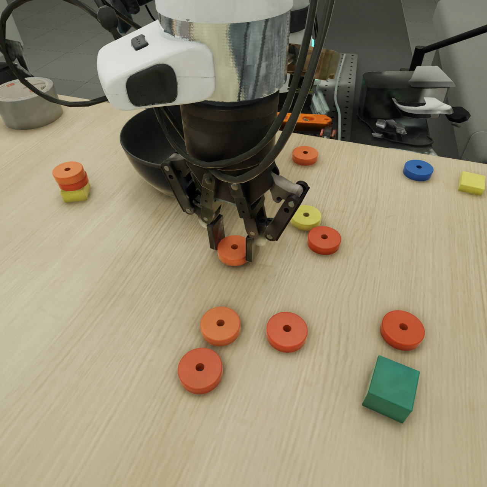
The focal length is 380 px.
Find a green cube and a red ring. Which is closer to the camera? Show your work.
Green cube: at (393, 395), depth ≈ 27.9 cm
Red ring: at (318, 236), depth ≈ 42.0 cm
Comparison: 27.9 < 42.0
Closer to the camera: green cube
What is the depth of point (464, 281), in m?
0.385
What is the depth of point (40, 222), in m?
0.460
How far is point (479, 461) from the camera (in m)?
0.270
